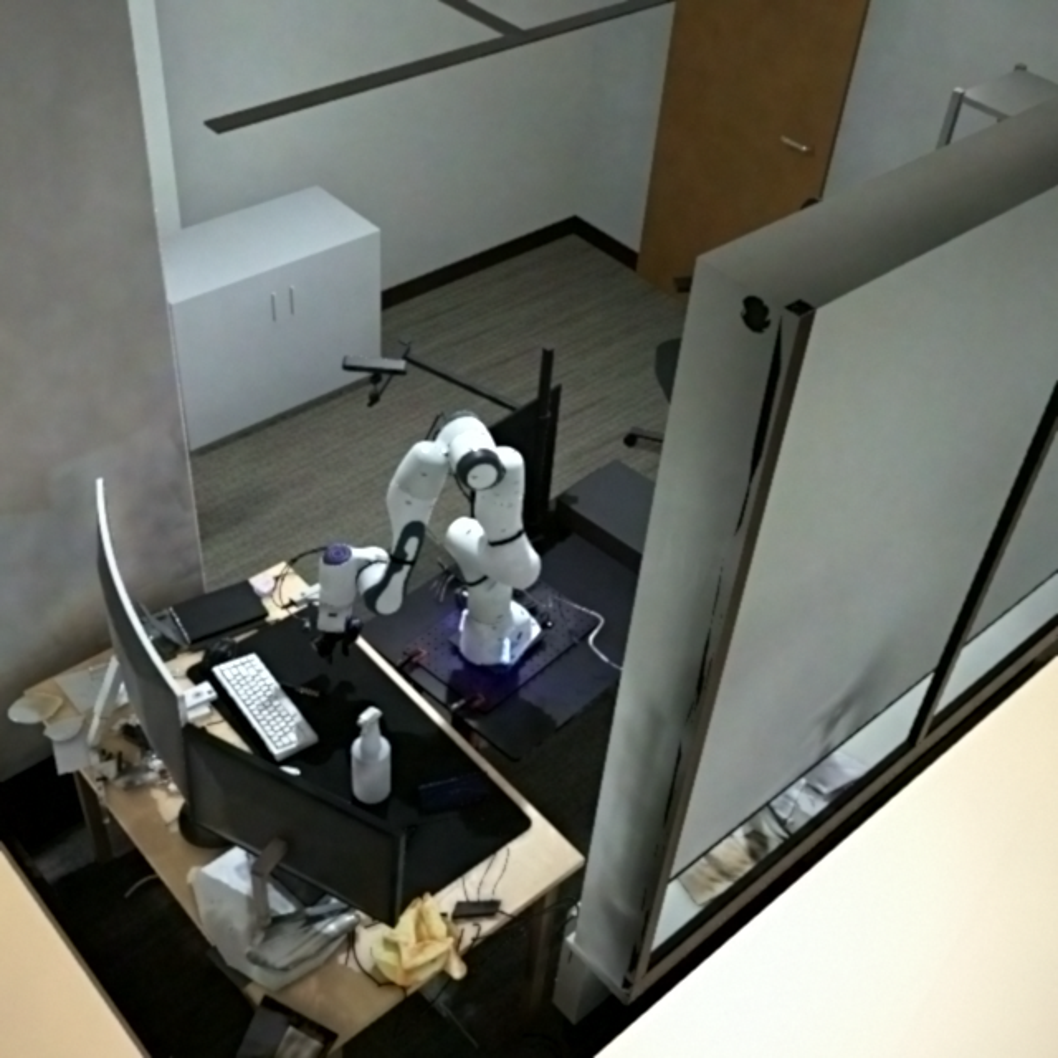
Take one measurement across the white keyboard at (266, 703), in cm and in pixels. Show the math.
Real size ≈ 11.3 cm
Edges: (246, 718), (282, 692)
Size in pixels = sqrt((282 - 246)^2 + (718 - 692)^2) = 44 px
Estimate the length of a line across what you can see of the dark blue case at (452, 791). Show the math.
Real size ≈ 17.1 cm
Edges: (418, 800), (489, 783)
Size in pixels = sqrt((489 - 418)^2 + (800 - 783)^2) = 73 px
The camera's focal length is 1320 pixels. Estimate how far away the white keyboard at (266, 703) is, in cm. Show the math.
Distance from the camera = focal length * real size / size in pixels = 1320 * 11.3 / 44 = 339.0 cm
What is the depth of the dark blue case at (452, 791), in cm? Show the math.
Distance from the camera = focal length * real size / size in pixels = 1320 * 17.1 / 73 = 309.2 cm
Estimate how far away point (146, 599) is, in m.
3.539
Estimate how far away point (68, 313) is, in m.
2.881
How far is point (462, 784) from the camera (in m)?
3.080
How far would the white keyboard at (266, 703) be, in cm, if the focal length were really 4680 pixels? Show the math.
Distance from the camera = focal length * real size / size in pixels = 4680 * 11.3 / 44 = 1201.9 cm
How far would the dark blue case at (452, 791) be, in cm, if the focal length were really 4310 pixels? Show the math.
Distance from the camera = focal length * real size / size in pixels = 4310 * 17.1 / 73 = 1009.6 cm
